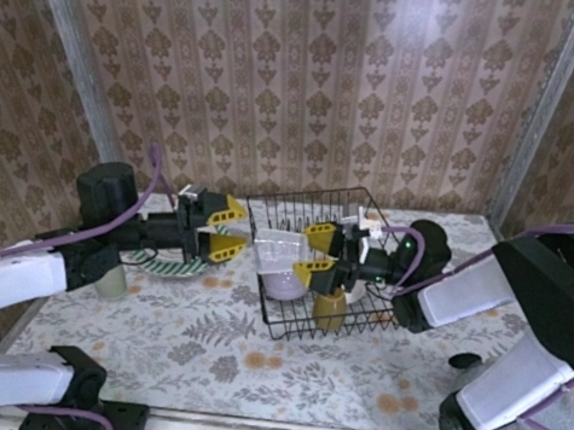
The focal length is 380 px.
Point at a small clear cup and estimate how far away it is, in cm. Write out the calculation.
Position in the image: (289, 244)
Opposite edges: (280, 230), (280, 272)
Size in pixels = 272 - 230 = 42 px
True size ≈ 6.8 cm
Distance from the camera = focal length * true size / size in pixels = 380 * 6.8 / 42 = 61.5 cm
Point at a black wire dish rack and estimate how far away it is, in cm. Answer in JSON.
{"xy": [272, 323], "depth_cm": 68.2}
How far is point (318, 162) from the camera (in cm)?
115.3
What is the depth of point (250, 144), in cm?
114.1
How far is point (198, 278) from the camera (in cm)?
94.0
